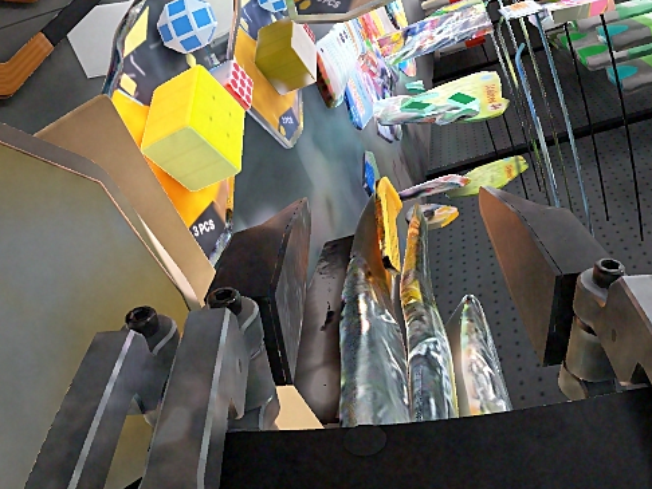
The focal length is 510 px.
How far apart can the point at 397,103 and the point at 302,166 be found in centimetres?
29.6

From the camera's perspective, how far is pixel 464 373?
44.2 centimetres

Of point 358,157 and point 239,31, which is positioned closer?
point 239,31

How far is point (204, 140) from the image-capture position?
29.8 cm

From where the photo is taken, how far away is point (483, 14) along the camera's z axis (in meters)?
0.797

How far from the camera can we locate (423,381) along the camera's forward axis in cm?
32.9

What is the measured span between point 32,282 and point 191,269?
3.60 inches

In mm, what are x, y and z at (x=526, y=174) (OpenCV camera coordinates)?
(434, -150, 1042)

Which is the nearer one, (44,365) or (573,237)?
(573,237)

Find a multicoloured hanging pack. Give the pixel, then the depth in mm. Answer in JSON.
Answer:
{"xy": [419, 27], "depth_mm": 832}

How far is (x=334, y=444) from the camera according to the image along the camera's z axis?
52 mm

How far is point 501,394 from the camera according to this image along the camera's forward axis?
421 mm

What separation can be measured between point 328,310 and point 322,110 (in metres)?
0.314

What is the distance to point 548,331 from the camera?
85 mm

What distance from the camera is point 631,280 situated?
6.0 cm

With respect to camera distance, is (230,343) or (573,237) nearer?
(230,343)

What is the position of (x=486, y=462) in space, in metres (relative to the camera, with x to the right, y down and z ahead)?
(0.016, 0.022, 0.047)

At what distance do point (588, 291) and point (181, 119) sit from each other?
266 millimetres
